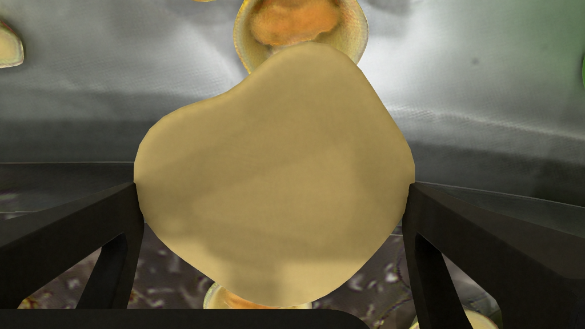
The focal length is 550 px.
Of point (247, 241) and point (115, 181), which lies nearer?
point (247, 241)

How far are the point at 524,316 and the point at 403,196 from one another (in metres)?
0.063

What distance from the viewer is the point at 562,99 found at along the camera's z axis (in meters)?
0.247

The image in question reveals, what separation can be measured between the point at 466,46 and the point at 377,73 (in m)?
0.039

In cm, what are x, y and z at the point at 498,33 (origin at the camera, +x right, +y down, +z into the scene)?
(8.7, -5.5, 23.3)

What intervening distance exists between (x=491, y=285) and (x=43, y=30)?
0.214m

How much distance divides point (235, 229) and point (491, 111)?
0.510 ft

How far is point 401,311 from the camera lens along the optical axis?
305 mm

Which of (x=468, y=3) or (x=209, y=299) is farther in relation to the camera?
(x=209, y=299)

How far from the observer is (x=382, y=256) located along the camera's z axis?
11.27 inches

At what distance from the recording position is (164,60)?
238 mm

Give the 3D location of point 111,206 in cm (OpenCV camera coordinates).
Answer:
(-3.9, 0.9, 11.8)

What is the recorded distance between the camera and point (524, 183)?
268 millimetres

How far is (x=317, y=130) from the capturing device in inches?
5.08

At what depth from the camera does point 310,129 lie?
0.423 ft

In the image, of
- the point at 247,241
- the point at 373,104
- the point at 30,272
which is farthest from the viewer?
the point at 247,241

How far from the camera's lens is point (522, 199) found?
10.12 inches
